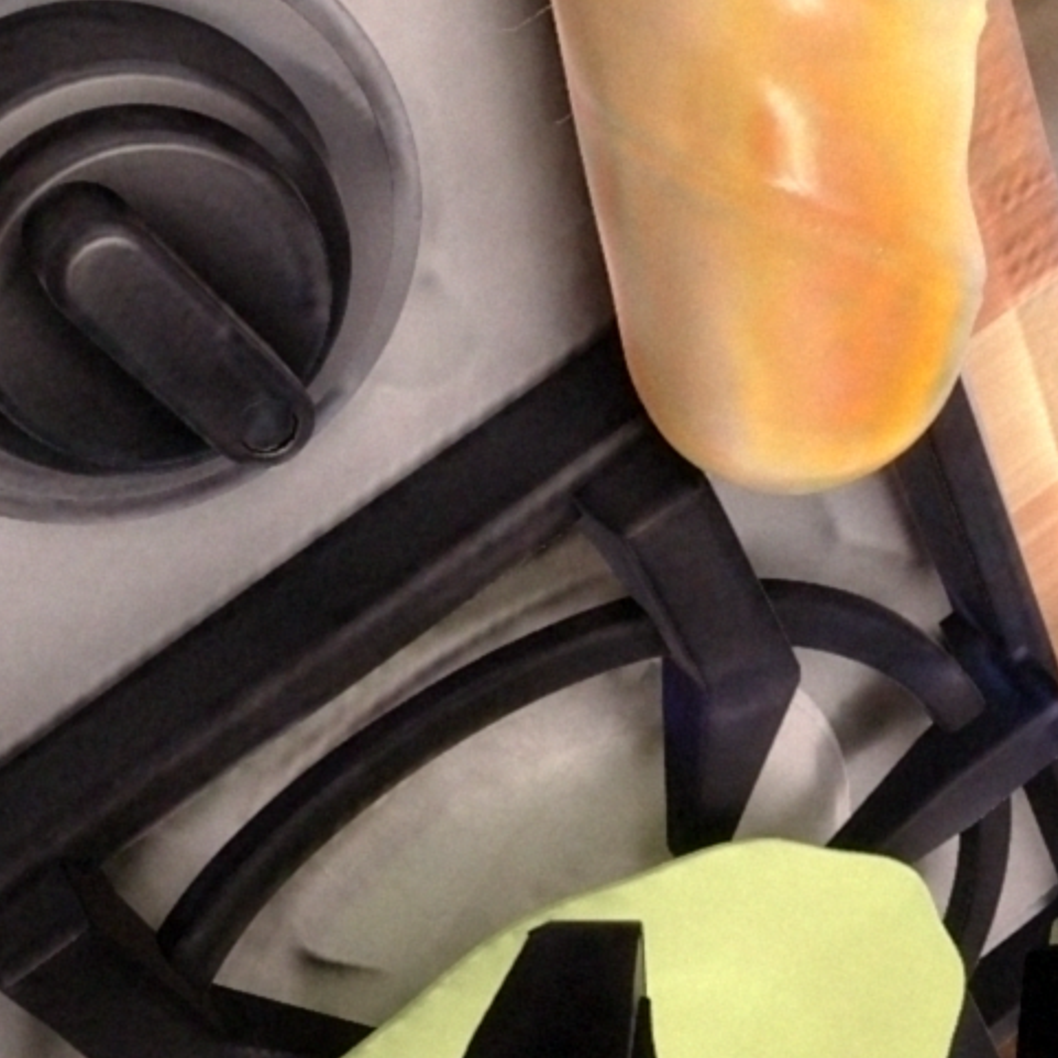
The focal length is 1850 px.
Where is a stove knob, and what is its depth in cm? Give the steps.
Pixel: (130, 326)
Endpoints: (140, 2), (140, 477)
Size in pixels = 477 - 2 = 475 px
Actual size: about 3.4 cm
Depth = focal length * actual size / size in pixels = 1850 * 3.4 / 475 = 13.2 cm
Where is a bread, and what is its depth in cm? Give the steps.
Pixel: (847, 82)
Endpoints: (587, 181), (974, 103)
Size in pixels = sqrt((974 - 587)^2 + (181 - 103)^2) = 395 px
Actual size: about 3.1 cm
Depth = focal length * actual size / size in pixels = 1850 * 3.1 / 395 = 14.5 cm
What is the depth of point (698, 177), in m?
0.137
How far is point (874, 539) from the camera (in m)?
0.207
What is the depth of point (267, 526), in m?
0.164
